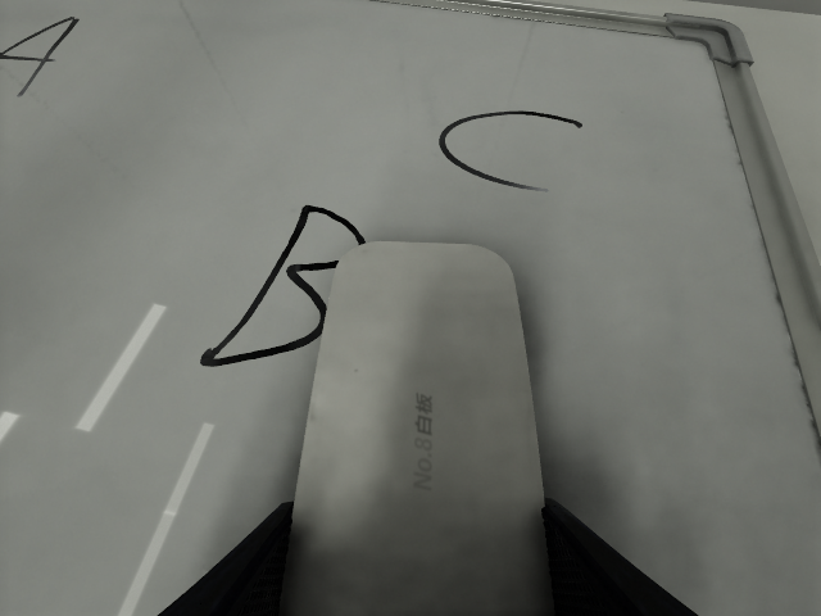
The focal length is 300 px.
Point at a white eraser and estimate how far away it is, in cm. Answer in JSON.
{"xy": [458, 447], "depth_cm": 7.4}
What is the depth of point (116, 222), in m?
0.139
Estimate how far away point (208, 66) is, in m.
0.187
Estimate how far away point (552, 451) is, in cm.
10.2
